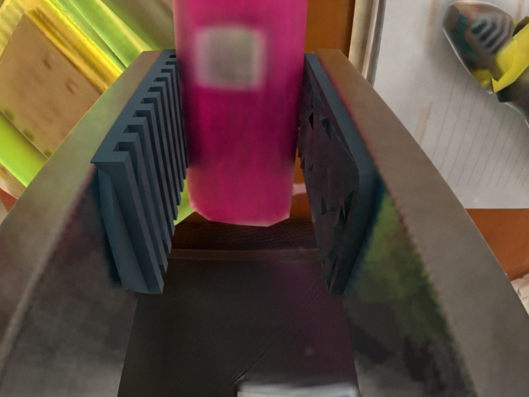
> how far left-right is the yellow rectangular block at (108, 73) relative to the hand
1.9 inches left, more or less.
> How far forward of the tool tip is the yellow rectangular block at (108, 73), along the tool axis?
That'd be 1.7 inches.
